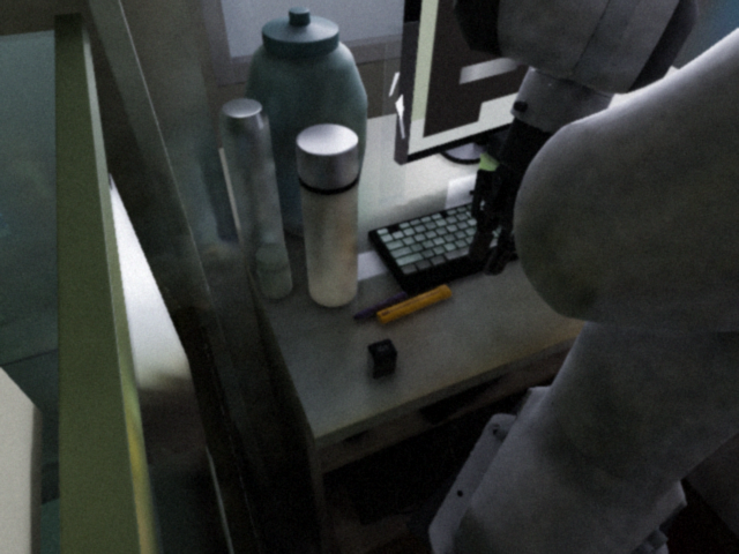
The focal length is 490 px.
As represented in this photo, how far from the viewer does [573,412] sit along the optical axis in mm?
353

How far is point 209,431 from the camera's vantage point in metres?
0.586

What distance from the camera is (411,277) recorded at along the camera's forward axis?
666mm

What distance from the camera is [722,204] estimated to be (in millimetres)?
177

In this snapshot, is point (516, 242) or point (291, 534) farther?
point (291, 534)

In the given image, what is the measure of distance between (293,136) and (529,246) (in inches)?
16.46

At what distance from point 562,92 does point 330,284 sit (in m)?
0.327

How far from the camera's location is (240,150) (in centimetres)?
53.4

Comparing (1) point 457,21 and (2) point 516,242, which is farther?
(1) point 457,21

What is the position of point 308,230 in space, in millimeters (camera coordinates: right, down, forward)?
(-69, -53, 558)

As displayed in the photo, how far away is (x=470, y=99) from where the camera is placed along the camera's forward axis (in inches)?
29.87

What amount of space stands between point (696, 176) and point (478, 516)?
321mm

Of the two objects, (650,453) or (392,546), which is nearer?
(650,453)

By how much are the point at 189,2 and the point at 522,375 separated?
2.918ft

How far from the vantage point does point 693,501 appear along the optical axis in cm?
120.8

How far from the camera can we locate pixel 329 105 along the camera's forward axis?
57.5cm

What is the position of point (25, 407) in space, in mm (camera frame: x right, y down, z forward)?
(-116, 44, 166)
